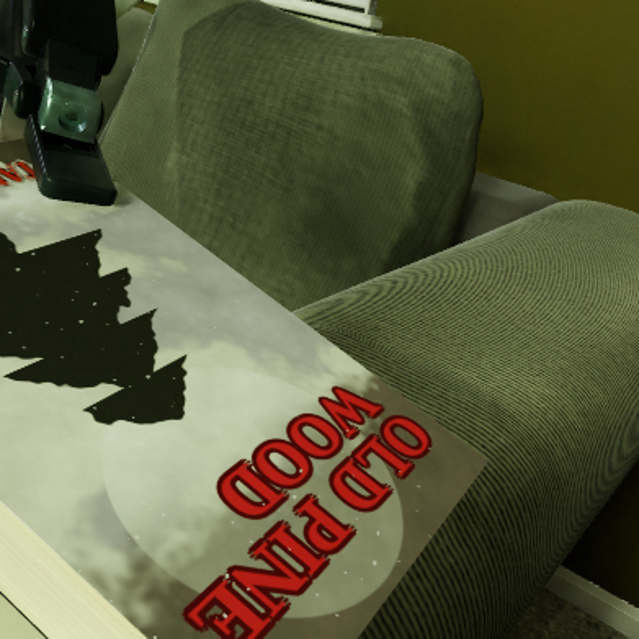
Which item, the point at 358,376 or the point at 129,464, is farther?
the point at 358,376

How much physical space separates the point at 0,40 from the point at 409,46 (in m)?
0.711

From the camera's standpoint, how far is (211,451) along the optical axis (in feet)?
0.542

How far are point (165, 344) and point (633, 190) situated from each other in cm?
114.7

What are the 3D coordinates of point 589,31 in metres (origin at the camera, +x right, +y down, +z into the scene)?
(0.403, -0.427, 1.192)

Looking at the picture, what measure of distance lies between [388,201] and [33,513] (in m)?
0.843

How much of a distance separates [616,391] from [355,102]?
0.490m

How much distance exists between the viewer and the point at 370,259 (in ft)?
3.116

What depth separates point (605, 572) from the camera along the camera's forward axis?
52.32 inches

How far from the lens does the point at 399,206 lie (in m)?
0.949

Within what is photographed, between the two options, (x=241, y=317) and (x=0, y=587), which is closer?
(x=0, y=587)

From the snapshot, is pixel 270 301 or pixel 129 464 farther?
pixel 270 301

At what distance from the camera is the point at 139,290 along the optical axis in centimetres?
20.1

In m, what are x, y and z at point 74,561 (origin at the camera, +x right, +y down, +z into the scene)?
(-0.044, 0.043, 0.130)

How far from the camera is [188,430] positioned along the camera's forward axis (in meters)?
0.167

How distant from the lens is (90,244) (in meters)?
0.208

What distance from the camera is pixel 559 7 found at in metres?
1.211
